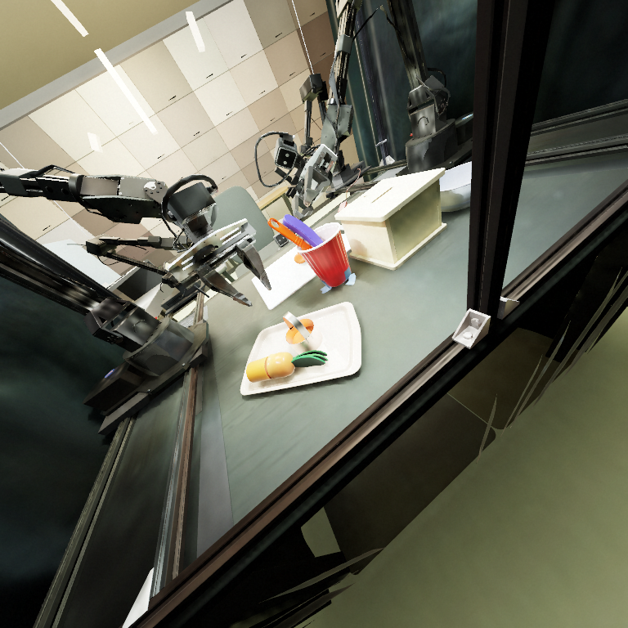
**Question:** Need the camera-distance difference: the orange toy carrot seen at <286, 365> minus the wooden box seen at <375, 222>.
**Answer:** approx. -5.0 cm

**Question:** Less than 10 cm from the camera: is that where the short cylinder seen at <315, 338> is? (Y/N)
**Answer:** N

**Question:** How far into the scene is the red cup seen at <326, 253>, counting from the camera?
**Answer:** approx. 36.3 cm

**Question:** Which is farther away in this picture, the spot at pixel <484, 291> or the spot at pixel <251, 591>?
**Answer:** the spot at pixel <251, 591>

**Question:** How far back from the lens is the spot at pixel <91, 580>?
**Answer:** approx. 24.1 cm

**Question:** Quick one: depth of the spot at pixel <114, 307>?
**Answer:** approx. 41.6 cm

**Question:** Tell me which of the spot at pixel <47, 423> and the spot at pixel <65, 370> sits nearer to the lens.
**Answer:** the spot at pixel <47, 423>

